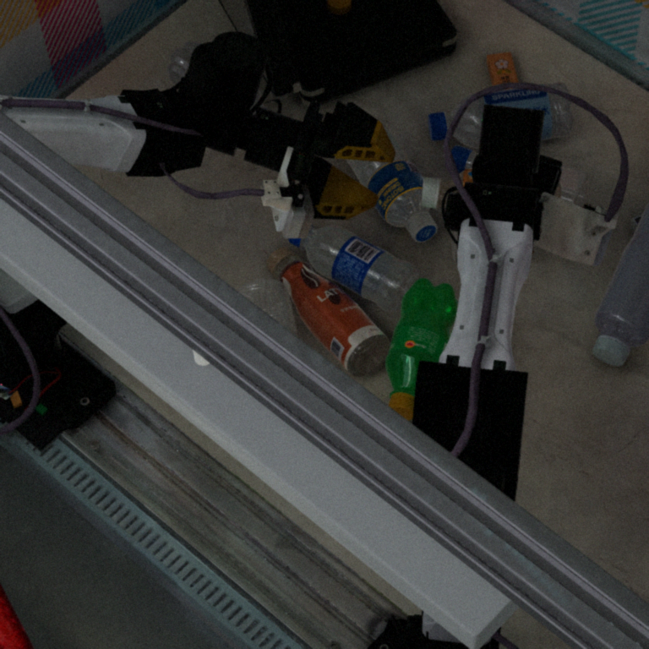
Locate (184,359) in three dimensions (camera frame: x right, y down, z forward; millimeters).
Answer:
(-76, 19, 1068)

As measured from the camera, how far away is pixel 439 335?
82.75 inches

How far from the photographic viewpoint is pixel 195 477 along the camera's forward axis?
6.829 ft

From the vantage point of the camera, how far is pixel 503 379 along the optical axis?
1582 millimetres

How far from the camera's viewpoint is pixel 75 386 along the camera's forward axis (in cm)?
213.6

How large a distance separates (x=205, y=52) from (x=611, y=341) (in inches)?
21.23

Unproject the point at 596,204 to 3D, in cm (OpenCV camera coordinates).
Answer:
(31.2, -13.8, 225.7)

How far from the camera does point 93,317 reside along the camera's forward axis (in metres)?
1.09

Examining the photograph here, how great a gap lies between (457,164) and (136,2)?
50.9 centimetres

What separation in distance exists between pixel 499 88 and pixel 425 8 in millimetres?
690

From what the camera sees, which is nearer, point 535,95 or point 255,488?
point 255,488

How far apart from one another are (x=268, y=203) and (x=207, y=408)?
896 millimetres

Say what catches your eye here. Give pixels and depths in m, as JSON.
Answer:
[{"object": "clear plastic bottle", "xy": [373, 280], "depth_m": 2.152}, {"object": "brown plastic bottle", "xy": [310, 292], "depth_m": 2.143}]

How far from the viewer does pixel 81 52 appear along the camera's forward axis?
97.06 inches

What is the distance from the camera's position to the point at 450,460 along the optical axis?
3.087 ft

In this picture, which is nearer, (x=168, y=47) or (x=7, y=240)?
(x=7, y=240)

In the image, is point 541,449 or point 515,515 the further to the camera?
point 541,449

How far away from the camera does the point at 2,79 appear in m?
2.38
